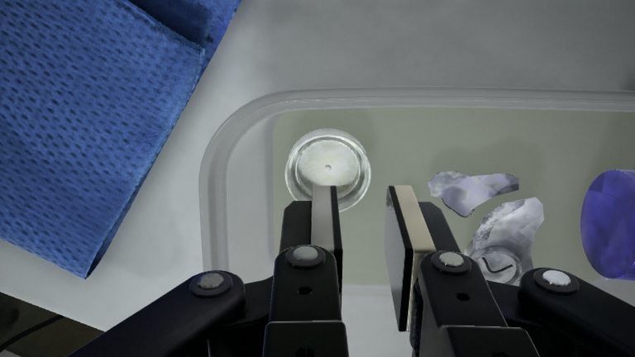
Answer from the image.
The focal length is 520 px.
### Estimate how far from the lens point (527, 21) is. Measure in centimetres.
Its depth is about 18.3 centimetres.

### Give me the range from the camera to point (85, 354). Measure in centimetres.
Looks like 7.8 centimetres.

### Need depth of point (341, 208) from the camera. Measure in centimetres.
19.9 centimetres, roughly.

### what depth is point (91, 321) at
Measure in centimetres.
The depth is 23.2 centimetres.

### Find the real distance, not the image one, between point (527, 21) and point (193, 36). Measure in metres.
Looks like 0.118 metres.

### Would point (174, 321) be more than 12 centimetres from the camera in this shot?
no

